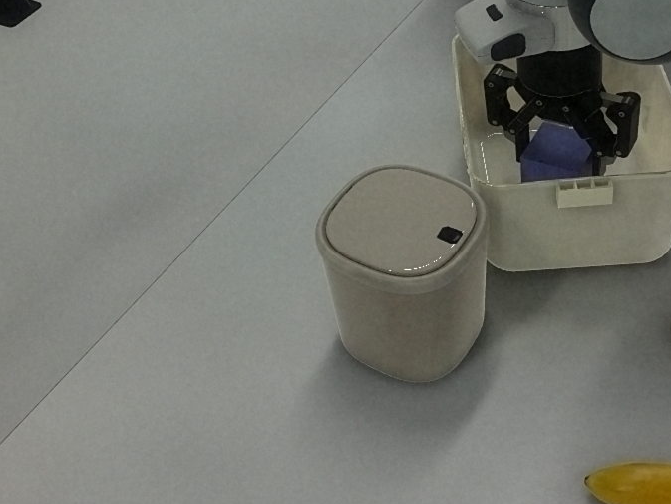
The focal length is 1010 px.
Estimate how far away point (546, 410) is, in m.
0.834
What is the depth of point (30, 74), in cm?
137.6
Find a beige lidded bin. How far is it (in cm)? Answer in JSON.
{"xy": [384, 290], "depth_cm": 79.9}
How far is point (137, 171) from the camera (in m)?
1.172
